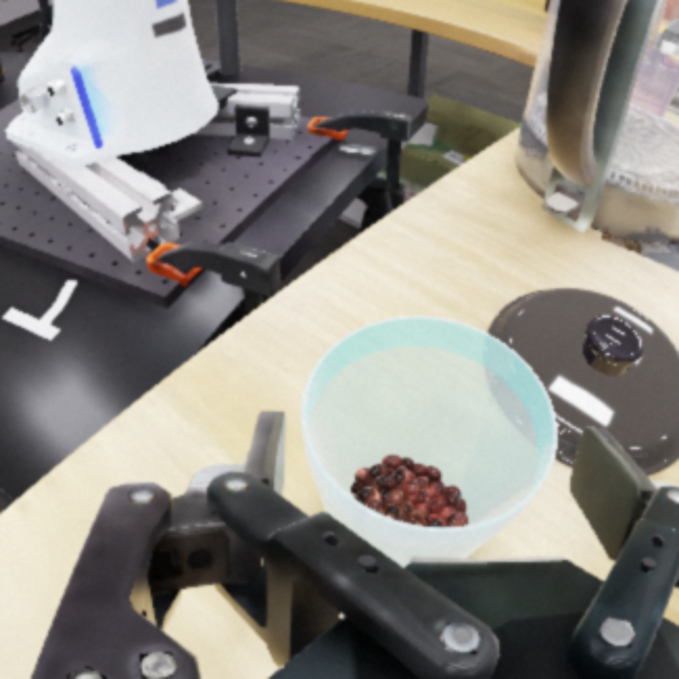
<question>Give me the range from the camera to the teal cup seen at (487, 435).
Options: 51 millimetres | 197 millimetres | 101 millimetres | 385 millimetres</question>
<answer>197 millimetres</answer>
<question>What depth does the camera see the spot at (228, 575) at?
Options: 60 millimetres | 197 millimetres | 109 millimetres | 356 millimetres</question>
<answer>109 millimetres</answer>
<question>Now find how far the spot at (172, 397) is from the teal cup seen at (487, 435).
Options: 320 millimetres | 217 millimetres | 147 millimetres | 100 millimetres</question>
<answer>147 millimetres</answer>
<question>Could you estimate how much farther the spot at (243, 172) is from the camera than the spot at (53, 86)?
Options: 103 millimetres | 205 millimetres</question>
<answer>103 millimetres</answer>
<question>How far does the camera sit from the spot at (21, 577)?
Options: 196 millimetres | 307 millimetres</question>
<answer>196 millimetres</answer>
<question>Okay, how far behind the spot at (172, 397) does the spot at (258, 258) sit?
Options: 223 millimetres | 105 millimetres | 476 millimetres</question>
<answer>105 millimetres</answer>
